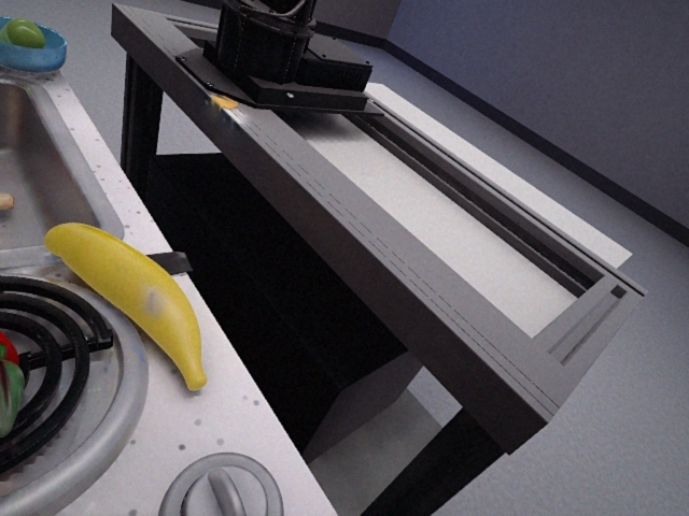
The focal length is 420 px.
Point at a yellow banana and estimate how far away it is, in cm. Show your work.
Location: (179, 339)
Edge pixels: (68, 223), (201, 353)
Apparent span = sqrt((201 - 68)^2 + (353 - 223)^2) = 186 px
Physical span ≈ 10.7 cm
Distance from the camera = focal length * physical span / apparent span = 420 * 10.7 / 186 = 24.2 cm
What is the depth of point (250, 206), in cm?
62.3
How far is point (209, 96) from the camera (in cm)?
44.2
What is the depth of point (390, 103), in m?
0.84
